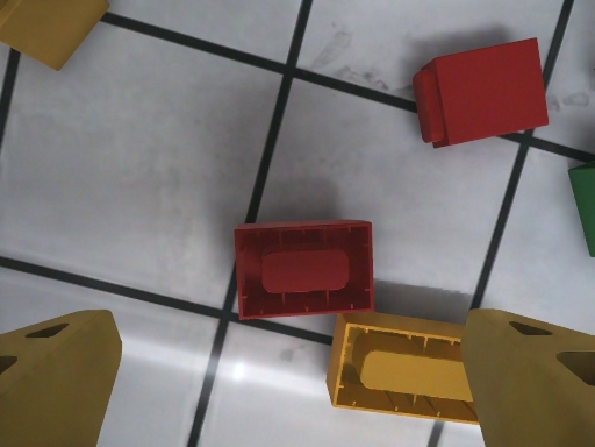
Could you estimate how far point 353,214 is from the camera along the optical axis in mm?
172

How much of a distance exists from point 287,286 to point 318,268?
0.042ft

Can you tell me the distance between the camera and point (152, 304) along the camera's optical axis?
0.170m

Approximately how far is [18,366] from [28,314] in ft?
0.391

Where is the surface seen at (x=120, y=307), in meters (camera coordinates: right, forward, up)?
(-0.071, 0.170, -0.034)

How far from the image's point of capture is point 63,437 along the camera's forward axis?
7.5 cm

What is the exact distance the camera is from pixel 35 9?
0.128 m

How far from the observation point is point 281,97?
16.5cm

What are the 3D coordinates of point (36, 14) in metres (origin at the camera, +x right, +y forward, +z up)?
(-0.080, 0.130, 0.064)

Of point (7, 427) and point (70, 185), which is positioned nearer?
point (7, 427)

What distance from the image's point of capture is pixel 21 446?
0.209 ft

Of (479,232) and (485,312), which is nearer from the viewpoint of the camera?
(485,312)

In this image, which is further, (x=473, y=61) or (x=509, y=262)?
(x=509, y=262)

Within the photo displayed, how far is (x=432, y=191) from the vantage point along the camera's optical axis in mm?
173

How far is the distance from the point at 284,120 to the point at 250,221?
0.137 ft

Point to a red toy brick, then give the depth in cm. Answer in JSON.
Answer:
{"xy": [325, 256], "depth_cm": 14.8}

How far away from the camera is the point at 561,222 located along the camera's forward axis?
17.7cm

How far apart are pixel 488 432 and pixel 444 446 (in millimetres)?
115
